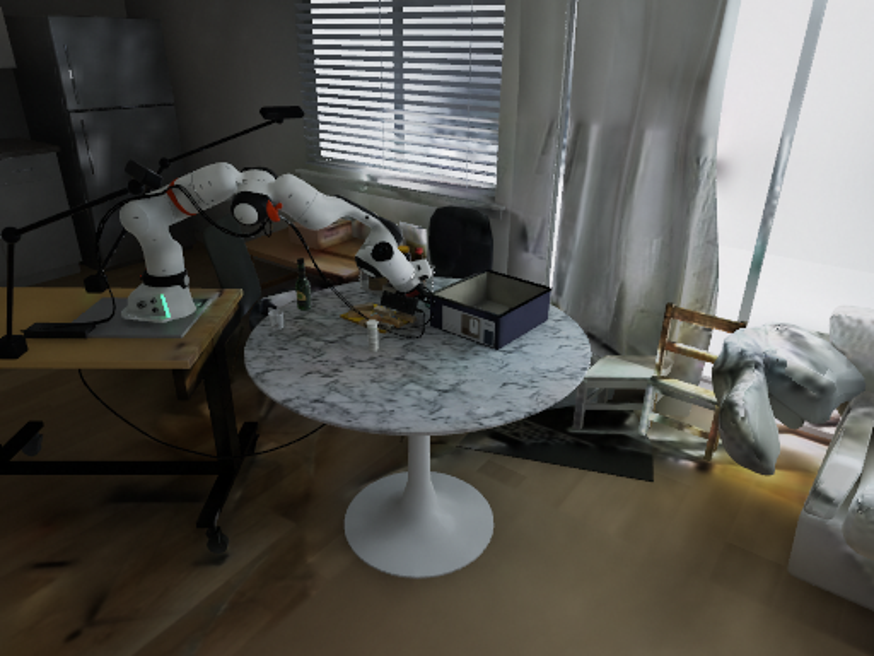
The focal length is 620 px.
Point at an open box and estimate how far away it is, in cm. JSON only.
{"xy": [490, 322], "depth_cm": 181.7}
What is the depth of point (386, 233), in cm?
192.0
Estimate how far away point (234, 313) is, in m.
2.266
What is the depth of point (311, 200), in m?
1.791
